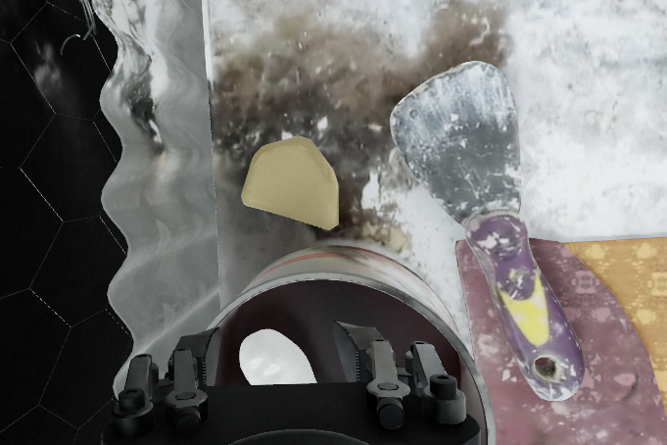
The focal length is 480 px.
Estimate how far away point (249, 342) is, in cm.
32.4
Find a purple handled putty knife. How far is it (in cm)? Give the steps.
Position in the image: (473, 103)
Endpoints: (431, 77), (582, 350)
Apparent size = √((582 − 431)² + (350 − 77)²) = 312 px
Physical size ≈ 18.5 cm
Depth = focal length × physical size ÷ apparent size = 480 × 18.5 ÷ 312 = 28.5 cm
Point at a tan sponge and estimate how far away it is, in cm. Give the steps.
Position in the image: (287, 168)
Endpoints: (250, 164), (338, 190)
Apparent size = √((338 − 250)² + (190 − 164)²) = 92 px
Physical size ≈ 5.7 cm
Depth = focal length × physical size ÷ apparent size = 480 × 5.7 ÷ 92 = 29.7 cm
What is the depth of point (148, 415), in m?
0.117
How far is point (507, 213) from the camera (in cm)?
28.7
